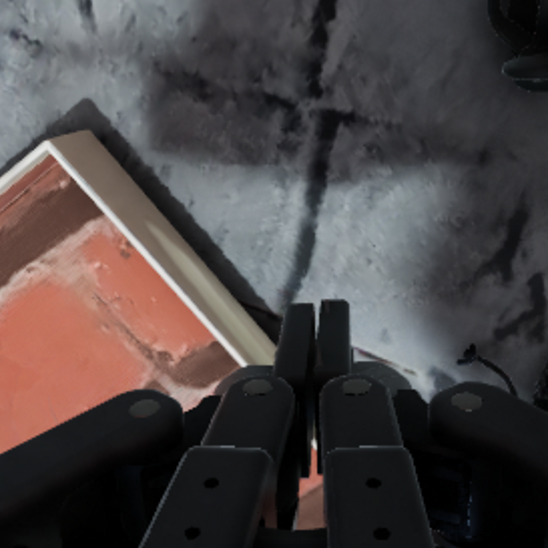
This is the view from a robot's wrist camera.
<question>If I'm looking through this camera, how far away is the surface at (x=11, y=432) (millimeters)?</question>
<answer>303 mm</answer>
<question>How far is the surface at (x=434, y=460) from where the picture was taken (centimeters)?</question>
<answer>11.1 cm</answer>
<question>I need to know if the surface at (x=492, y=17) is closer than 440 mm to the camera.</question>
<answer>yes</answer>
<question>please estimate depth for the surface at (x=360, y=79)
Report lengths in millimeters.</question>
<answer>244 mm</answer>
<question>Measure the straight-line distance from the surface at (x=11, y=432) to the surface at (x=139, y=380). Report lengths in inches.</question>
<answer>2.4 in</answer>
